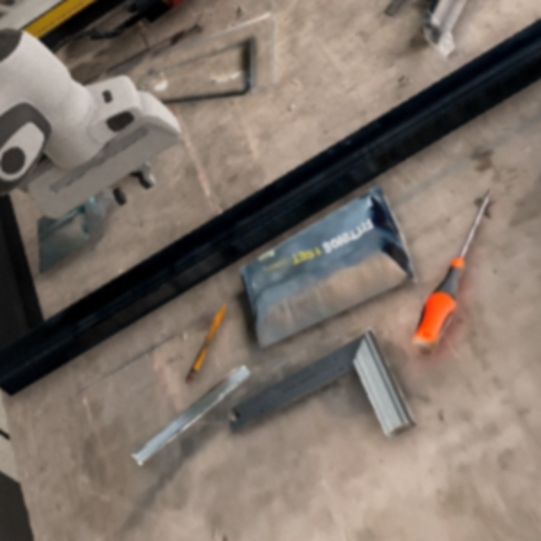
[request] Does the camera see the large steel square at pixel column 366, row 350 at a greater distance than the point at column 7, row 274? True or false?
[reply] False.
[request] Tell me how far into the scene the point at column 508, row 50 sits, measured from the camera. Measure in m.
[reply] 1.44 m.
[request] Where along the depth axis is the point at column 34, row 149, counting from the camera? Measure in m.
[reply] 1.33 m.
